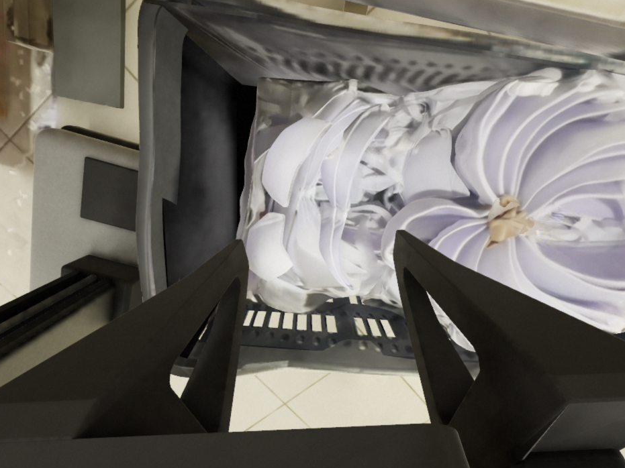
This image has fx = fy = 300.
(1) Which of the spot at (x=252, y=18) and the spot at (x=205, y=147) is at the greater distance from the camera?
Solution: spot at (x=205, y=147)
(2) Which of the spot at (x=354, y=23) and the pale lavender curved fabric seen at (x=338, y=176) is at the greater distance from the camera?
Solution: pale lavender curved fabric seen at (x=338, y=176)
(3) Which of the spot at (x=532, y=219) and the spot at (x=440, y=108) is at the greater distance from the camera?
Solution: spot at (x=440, y=108)
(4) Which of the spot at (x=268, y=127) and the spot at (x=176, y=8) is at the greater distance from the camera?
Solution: spot at (x=268, y=127)
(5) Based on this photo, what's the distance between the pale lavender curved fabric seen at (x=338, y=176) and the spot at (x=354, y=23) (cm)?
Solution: 14.9
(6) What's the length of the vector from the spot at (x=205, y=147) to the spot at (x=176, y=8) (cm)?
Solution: 16.1
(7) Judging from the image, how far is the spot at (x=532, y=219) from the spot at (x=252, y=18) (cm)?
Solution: 30.5
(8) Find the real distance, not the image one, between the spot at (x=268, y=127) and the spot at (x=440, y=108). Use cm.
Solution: 21.5
